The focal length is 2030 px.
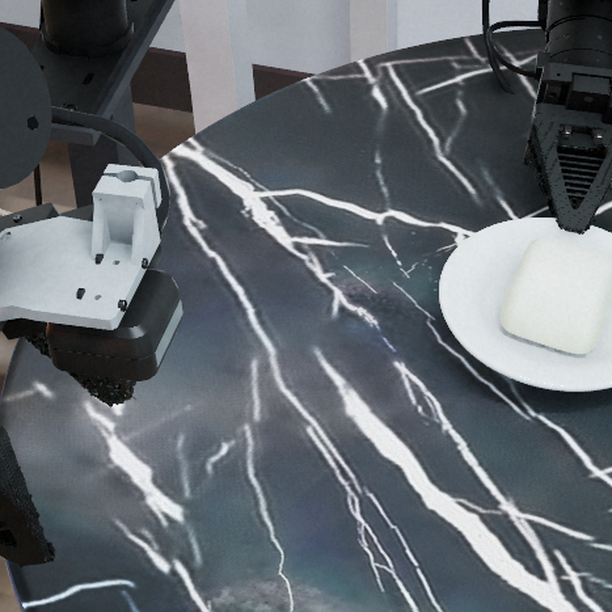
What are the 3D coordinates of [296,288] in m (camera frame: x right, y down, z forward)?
(-0.006, -0.012, 1.372)

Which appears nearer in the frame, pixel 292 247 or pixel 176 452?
pixel 176 452

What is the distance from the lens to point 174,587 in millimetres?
1186

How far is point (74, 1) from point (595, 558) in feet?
1.957

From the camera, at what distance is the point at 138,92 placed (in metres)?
2.716

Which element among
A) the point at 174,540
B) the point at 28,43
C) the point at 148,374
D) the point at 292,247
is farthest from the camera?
the point at 28,43

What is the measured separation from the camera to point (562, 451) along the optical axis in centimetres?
125.4

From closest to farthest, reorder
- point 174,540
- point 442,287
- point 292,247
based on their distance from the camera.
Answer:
point 174,540 → point 442,287 → point 292,247

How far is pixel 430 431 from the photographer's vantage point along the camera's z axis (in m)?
1.270

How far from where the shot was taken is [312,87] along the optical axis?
60.48 inches

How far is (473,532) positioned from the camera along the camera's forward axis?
1.208m

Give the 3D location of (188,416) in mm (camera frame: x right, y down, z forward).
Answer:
(-75, 70, 1288)

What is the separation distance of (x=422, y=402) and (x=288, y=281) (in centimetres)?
14.6

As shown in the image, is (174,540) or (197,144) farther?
(197,144)

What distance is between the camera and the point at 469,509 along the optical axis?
48.12 inches

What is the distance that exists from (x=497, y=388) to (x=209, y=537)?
217mm

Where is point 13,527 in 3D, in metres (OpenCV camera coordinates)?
(-0.113, 0.086, 0.784)

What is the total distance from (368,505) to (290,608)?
0.091m

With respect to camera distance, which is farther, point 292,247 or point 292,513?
point 292,247

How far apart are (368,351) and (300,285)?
0.263 feet

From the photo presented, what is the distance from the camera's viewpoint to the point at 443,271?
1316 mm

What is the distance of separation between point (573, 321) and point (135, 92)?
1.529 meters

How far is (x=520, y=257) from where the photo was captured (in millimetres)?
1343
